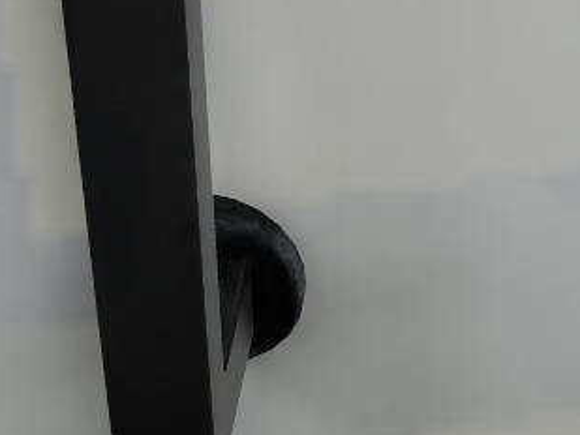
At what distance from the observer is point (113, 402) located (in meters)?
0.165

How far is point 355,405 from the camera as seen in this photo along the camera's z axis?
0.204 meters

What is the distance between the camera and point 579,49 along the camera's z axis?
17.1cm

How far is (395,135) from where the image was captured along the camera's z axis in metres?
0.179

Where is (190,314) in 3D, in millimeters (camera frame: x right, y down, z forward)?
(-9, 9, 156)

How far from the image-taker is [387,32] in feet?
0.563

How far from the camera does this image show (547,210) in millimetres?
184

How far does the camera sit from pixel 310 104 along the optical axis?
0.584ft

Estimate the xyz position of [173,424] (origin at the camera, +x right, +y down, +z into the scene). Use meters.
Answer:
(-0.012, 0.021, 0.165)

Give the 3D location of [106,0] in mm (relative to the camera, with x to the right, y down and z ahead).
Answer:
(-15, -18, 137)

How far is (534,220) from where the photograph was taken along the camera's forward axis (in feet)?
0.605

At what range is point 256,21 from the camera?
173 mm
